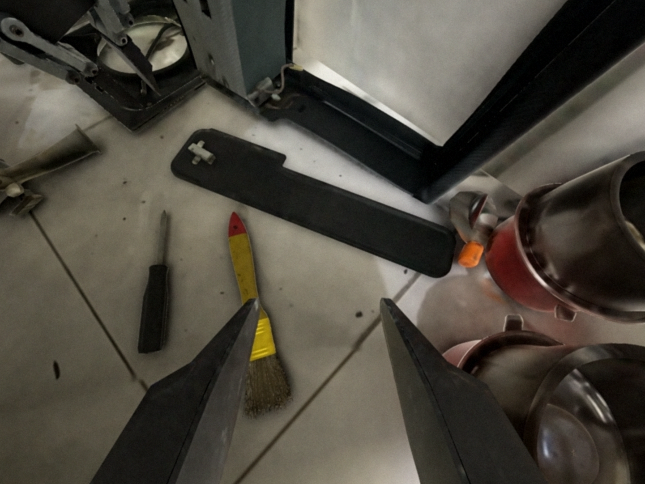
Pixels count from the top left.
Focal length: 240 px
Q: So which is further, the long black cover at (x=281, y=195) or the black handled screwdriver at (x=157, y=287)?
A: long black cover
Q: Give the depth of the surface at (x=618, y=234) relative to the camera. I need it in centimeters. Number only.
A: 15.6
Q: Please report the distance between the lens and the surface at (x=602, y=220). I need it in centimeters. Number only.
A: 16.2
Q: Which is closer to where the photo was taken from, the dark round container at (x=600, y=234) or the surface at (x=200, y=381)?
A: surface at (x=200, y=381)
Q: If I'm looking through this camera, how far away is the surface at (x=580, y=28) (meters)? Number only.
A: 0.154
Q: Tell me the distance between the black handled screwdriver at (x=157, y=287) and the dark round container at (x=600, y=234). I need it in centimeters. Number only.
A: 35.1
